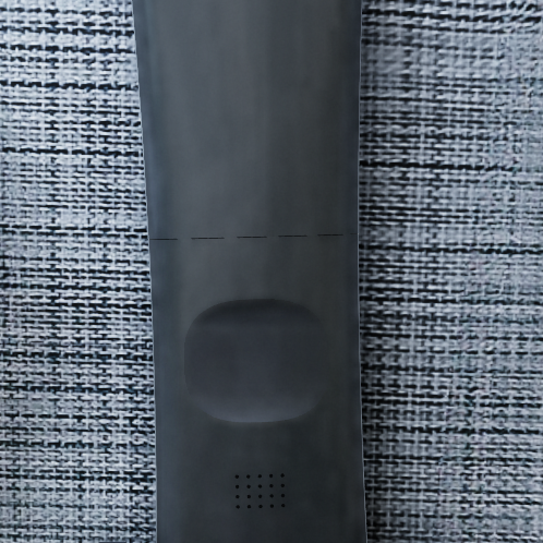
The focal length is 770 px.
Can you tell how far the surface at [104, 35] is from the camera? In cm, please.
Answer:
18.6 cm
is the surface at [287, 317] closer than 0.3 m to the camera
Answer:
yes
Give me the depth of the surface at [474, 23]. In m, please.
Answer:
0.188 m
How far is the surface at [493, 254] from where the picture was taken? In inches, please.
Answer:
7.5 in
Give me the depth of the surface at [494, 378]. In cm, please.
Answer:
19.3 cm
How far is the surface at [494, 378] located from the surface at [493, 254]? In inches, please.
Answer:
1.2 in
